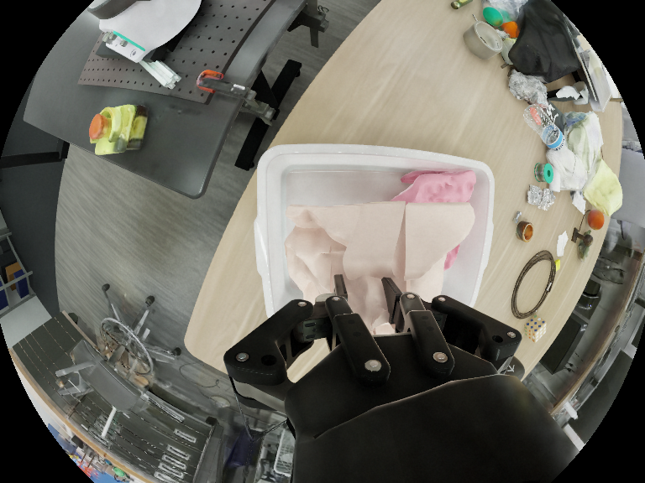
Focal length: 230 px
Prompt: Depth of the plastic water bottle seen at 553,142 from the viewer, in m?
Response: about 0.311 meters

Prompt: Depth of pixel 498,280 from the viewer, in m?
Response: about 0.436 meters

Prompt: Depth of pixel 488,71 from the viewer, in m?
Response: about 0.314 meters

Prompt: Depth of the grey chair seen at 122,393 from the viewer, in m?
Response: about 0.732 meters

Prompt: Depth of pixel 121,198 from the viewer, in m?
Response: about 1.029 meters

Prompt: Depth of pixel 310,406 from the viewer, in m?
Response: about 0.057 meters

